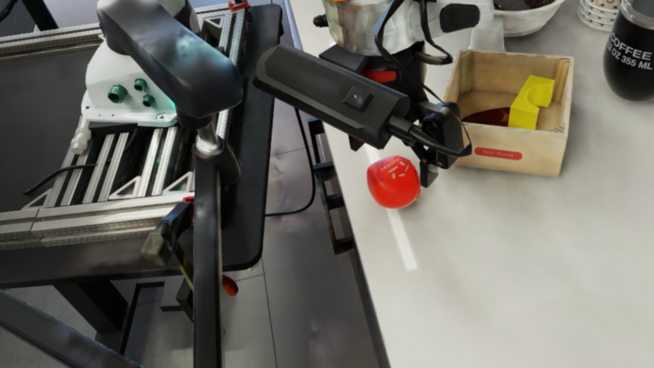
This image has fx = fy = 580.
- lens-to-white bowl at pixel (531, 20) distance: 75.7 centimetres
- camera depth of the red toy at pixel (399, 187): 59.5 centimetres
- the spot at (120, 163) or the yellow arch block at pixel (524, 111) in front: the yellow arch block at pixel (524, 111)
